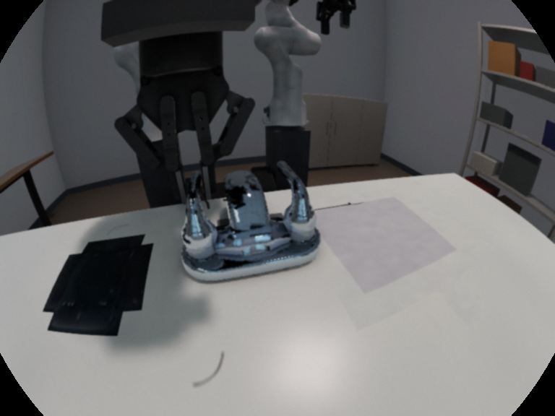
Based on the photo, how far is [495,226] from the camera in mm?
239

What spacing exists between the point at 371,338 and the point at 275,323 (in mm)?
73

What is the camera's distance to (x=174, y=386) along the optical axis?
0.313 ft

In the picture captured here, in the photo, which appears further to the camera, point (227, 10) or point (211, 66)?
point (211, 66)

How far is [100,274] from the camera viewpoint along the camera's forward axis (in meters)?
0.169

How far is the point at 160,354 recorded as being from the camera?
114mm

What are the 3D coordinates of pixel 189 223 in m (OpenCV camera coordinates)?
(-0.073, 0.013, 0.170)

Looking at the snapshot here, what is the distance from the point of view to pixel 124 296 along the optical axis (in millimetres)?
152

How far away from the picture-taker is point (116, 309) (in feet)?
0.454

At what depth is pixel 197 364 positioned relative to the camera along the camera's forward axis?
0.113 metres

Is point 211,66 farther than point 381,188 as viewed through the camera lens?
No

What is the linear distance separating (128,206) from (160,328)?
2059mm

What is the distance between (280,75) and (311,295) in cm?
73.5

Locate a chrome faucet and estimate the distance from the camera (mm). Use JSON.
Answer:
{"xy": [201, 249], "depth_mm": 177}

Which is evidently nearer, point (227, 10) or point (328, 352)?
point (227, 10)

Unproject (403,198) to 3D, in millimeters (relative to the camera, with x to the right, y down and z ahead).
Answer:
(209, -16, 316)

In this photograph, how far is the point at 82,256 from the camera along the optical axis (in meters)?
0.186

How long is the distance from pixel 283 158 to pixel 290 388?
2.499 feet
